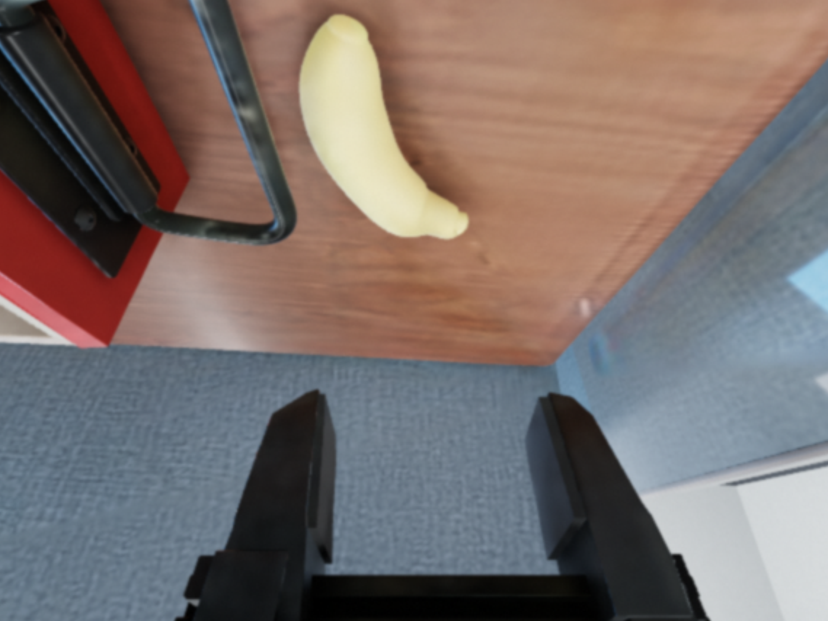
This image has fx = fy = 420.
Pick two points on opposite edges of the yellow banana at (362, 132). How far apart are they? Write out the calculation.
Actual span ≈ 8.0 cm
Edges: (312, 40), (419, 235)
Span in pixels = √((419 - 312)² + (235 - 40)²) = 222 px
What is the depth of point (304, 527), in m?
0.082
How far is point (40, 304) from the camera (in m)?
0.120
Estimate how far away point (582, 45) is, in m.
0.139
